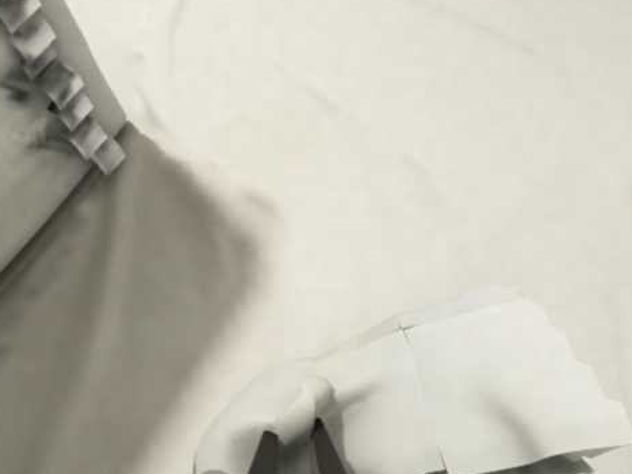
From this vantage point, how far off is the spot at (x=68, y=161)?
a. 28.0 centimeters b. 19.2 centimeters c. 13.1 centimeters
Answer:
a.
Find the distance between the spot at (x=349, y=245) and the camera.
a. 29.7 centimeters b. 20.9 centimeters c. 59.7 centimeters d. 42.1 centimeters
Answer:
a.
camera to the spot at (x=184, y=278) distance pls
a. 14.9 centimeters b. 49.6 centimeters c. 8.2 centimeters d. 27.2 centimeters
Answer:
d.
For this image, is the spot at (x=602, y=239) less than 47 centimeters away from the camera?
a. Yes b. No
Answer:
a.
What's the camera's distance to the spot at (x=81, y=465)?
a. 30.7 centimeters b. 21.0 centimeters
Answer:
b.
